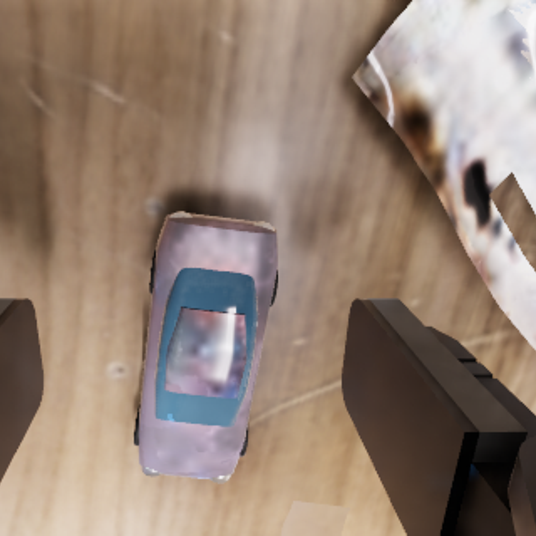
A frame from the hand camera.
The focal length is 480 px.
- Should the arm shift up or down, in the image from its camera, to be aimed at the small mauve toy car at [203, 357]?
A: up
B: down
- B
- How far forward is pixel [282, 260], measured from the fingertips along where the gripper points?
A: 0.054 m
B: 0.037 m
C: 0.080 m
- B
- sideways + vertical offset from gripper axis to pixel [173, 448]
A: 0.005 m left, then 0.040 m up
B: 0.005 m left, then 0.040 m down
- B
- Must the jaws be moved left so they line up with pixel [282, 260]?
A: Yes
B: No
- B
- how far is the small mauve toy car at [203, 357] in front of gripper along the direction its pointing
Use m.
- 0.015 m
- Q: in the tool frame, how should the end effector translate to align with pixel [121, 367]?
A: 0.019 m left, then 0.026 m down
B: 0.019 m left, then 0.026 m up
- A
- In the direction the gripper is pointing, how far off is pixel [121, 367]?
A: 0.018 m
B: 0.035 m
- B
